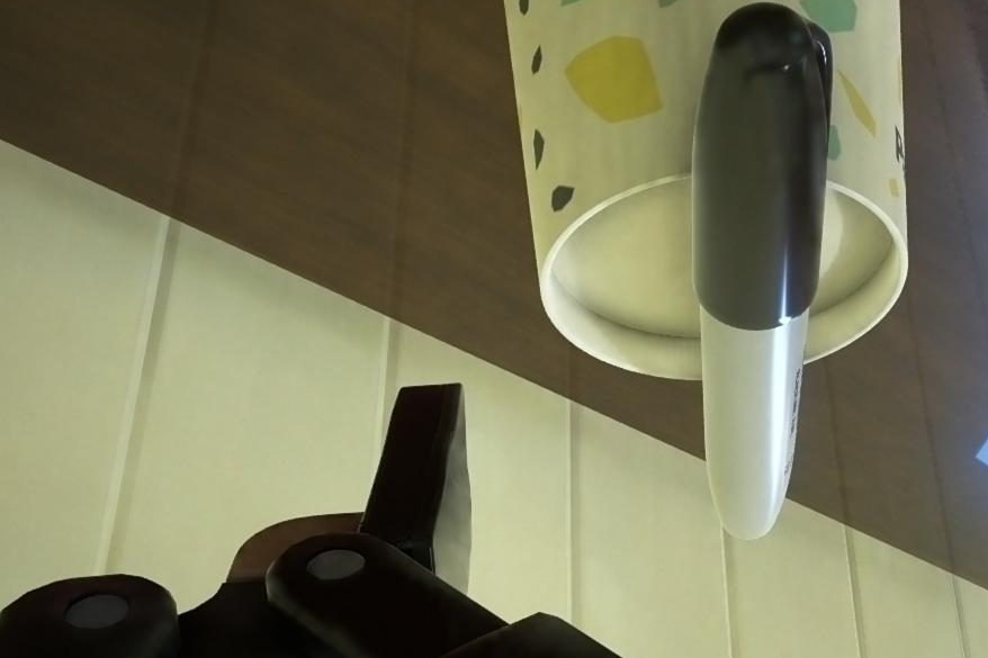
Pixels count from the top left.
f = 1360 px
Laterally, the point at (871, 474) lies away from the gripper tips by 8 centimetres right.
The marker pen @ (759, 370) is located 4 centimetres from the end effector's fingertips.
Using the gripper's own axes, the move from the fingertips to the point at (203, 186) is 13 centimetres left, 3 centimetres down and 21 centimetres forward.
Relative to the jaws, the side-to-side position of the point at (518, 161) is 4 centimetres left.
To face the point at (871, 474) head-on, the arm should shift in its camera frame down.
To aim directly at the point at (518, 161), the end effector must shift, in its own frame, down.
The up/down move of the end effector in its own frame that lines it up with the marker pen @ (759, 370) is 1 centimetre down.
